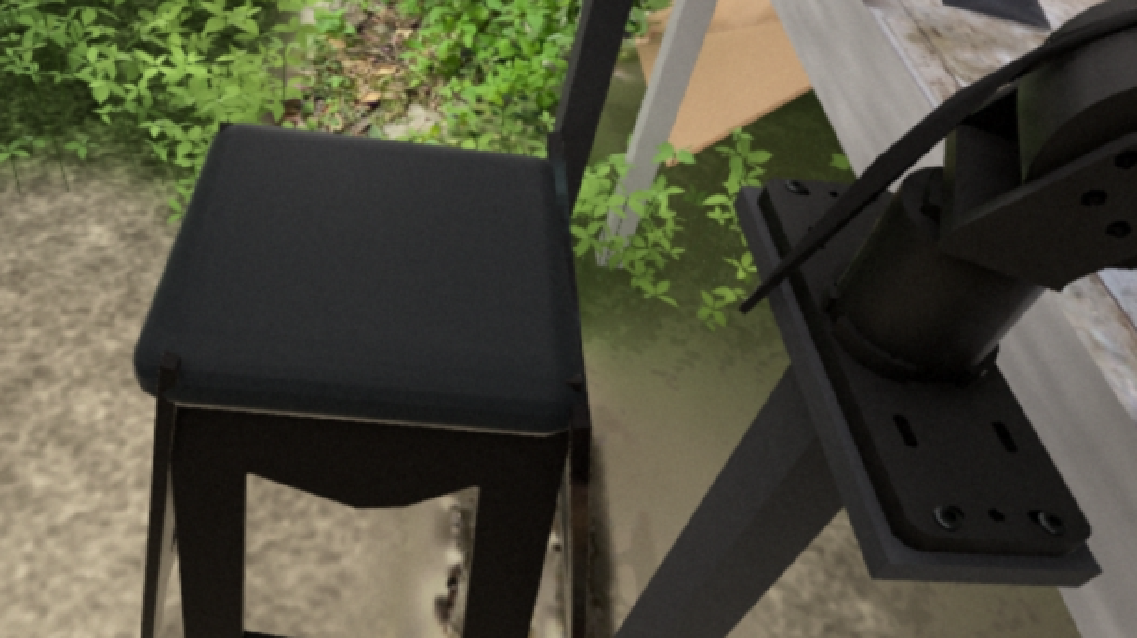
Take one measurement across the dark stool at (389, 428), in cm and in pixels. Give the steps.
True size ~ 30.0 cm
Edges: (154, 425), (591, 432)
Size in pixels = sqrt((591 - 154)**2 + (432 - 425)**2) = 437 px
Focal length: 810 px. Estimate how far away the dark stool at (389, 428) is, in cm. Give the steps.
Depth = focal length * true size / size in pixels = 810 * 30.0 / 437 = 55.6 cm
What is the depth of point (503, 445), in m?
0.592
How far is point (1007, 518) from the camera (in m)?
0.283
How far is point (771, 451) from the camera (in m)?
0.402
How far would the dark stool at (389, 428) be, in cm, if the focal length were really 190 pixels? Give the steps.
Depth = focal length * true size / size in pixels = 190 * 30.0 / 437 = 13.0 cm
